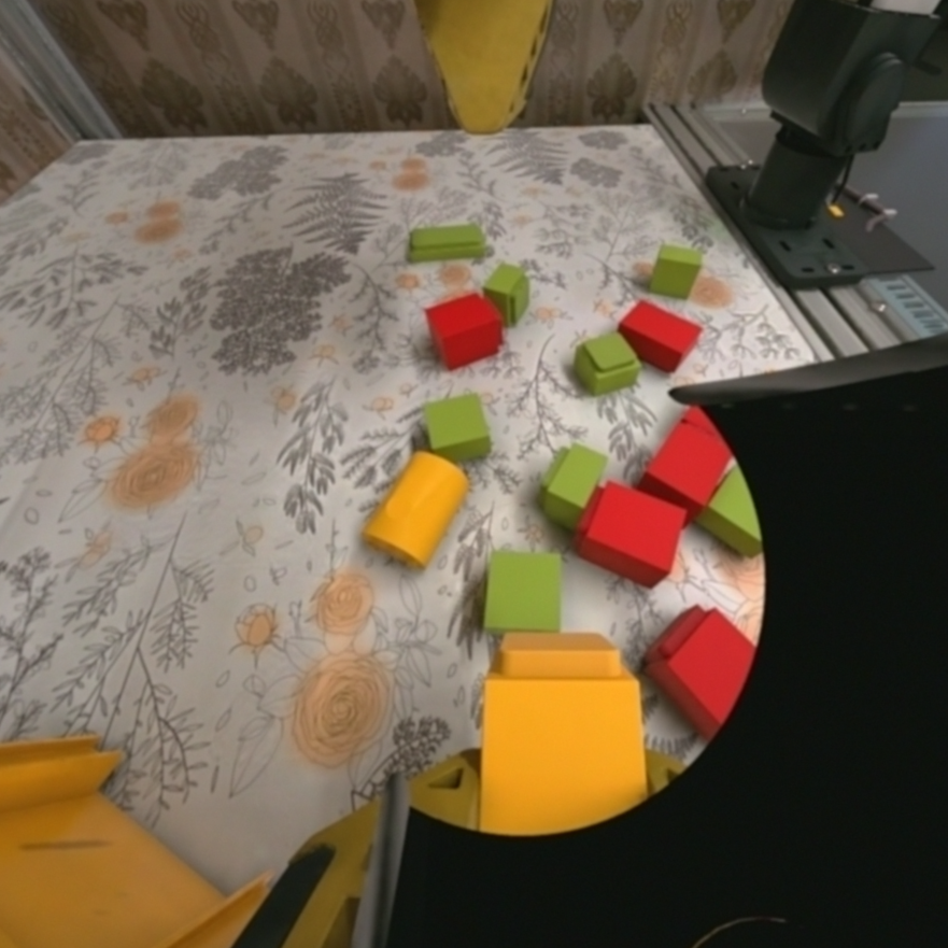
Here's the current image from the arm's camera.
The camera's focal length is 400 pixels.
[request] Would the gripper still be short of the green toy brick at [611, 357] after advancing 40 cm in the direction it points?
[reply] no
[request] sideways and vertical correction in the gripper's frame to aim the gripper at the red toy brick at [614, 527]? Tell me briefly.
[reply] You'd move 3.2 cm right and 1.5 cm up.
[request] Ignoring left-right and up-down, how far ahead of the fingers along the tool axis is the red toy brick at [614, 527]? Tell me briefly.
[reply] Approx. 9.5 cm.
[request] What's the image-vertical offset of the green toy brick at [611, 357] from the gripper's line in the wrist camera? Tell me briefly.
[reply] About 9.0 cm up.
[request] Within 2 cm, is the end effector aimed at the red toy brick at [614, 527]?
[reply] no
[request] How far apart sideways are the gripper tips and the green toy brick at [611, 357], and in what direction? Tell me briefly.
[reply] Approximately 4.6 cm right.
